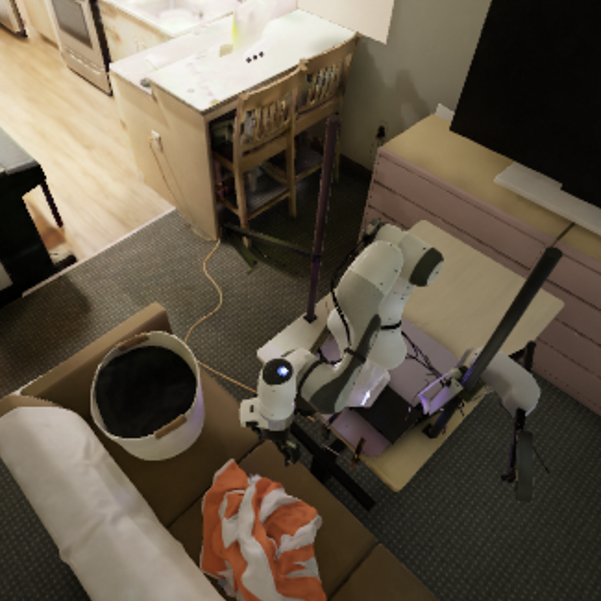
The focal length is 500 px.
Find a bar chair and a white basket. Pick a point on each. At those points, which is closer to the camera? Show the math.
Bar chair: at (269, 135), depth ≈ 280.4 cm
White basket: at (143, 448), depth ≈ 176.2 cm
Comparison: 176.2 < 280.4
Answer: white basket
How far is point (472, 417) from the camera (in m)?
2.502
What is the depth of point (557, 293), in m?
2.295
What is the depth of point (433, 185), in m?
2.490
